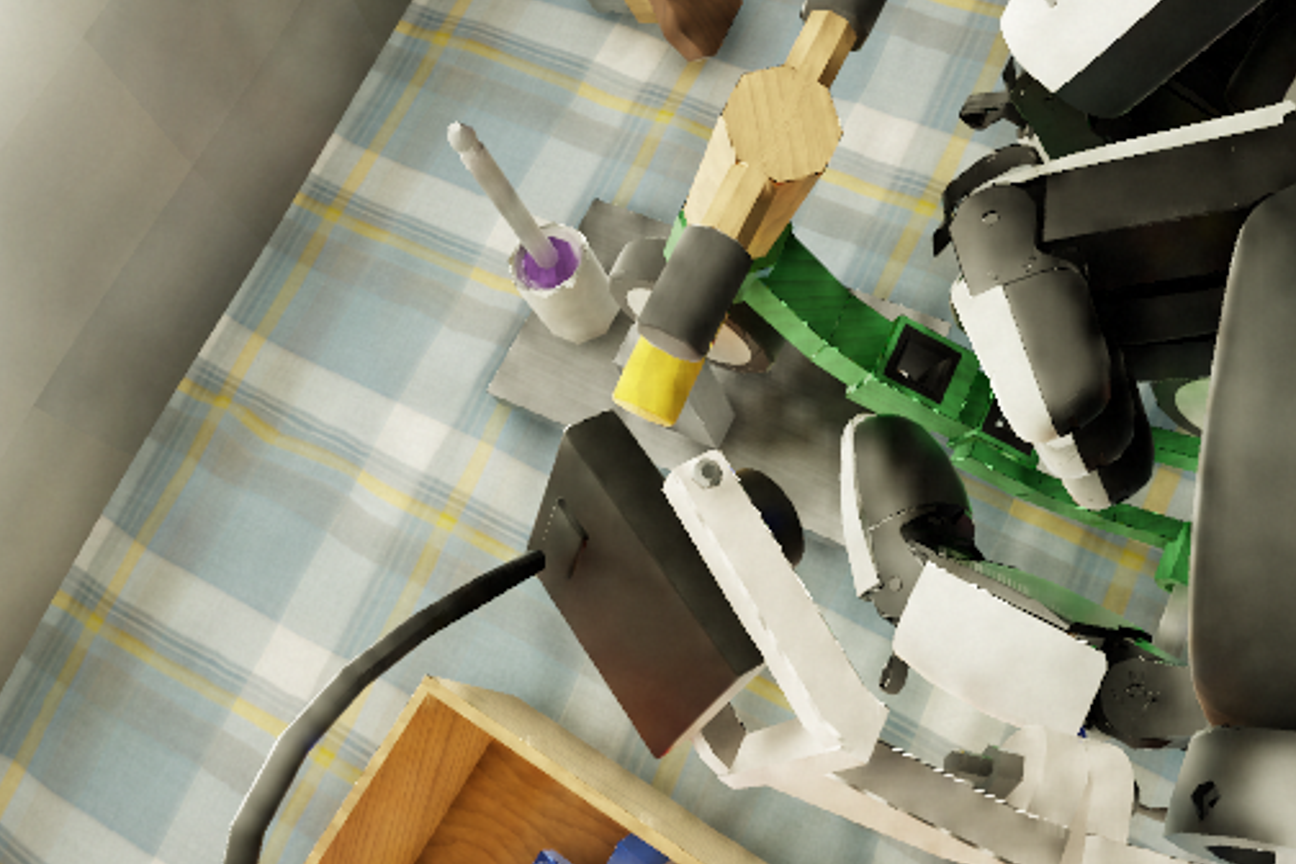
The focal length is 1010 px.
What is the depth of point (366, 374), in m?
0.388
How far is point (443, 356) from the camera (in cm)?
38.5
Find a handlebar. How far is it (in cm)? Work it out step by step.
Position in the image: (777, 104)
Edge pixels: (722, 110), (827, 162)
Apparent size = √((827 - 722)² + (162 - 110)²) = 117 px
Physical size ≈ 2.2 cm
Distance = focal length × physical size / apparent size = 1010 × 2.2 / 117 = 19.0 cm
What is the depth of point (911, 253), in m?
0.363
